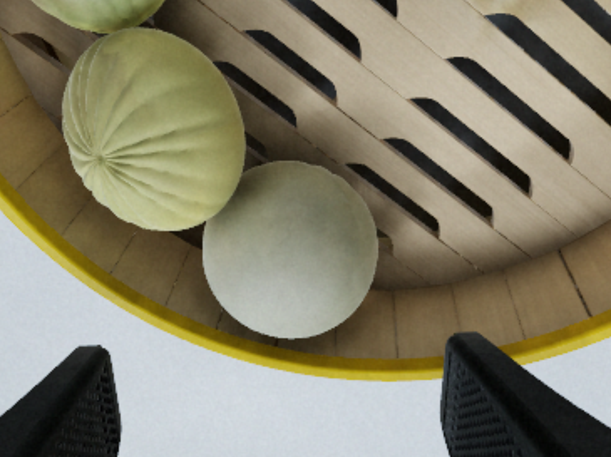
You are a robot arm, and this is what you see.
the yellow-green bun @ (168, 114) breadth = 46 millimeters
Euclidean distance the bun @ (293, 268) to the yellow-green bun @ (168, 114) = 49 millimeters
